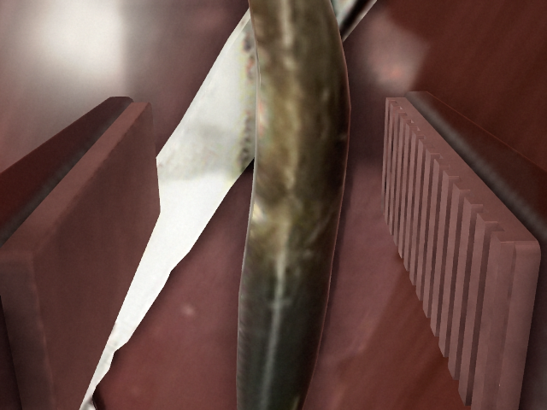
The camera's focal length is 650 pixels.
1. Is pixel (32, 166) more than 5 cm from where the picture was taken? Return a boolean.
true
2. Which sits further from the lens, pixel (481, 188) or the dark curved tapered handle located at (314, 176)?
dark curved tapered handle located at (314, 176)
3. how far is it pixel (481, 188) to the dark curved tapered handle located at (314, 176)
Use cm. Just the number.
4.7
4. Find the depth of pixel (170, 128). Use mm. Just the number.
124
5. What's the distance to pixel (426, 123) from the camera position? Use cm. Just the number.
8.8
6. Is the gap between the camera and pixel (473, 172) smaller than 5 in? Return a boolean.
true
